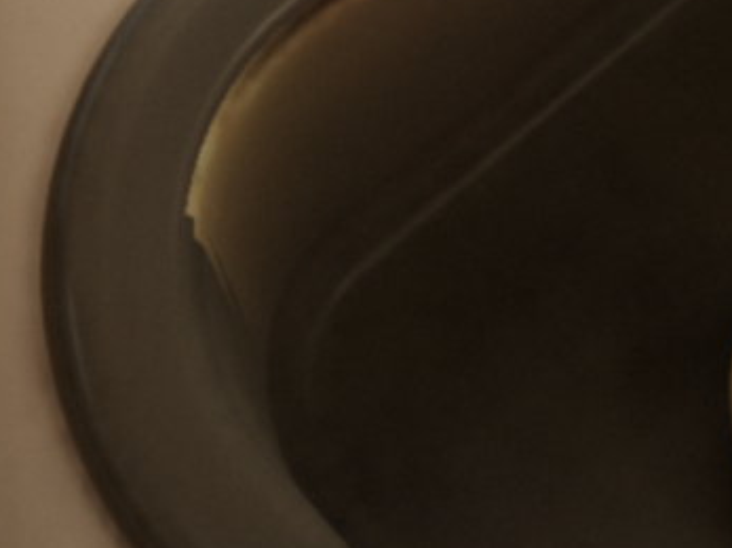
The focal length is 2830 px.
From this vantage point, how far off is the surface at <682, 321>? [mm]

324 millimetres.

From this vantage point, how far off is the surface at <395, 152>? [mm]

317 millimetres.

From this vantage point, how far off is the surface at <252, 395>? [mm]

293 millimetres.

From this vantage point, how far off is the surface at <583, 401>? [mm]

322 millimetres.

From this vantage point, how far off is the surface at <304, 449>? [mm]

318 millimetres.

